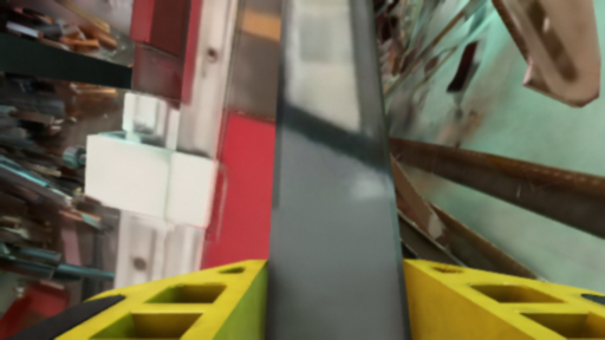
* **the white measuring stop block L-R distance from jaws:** Left: 0.12 m
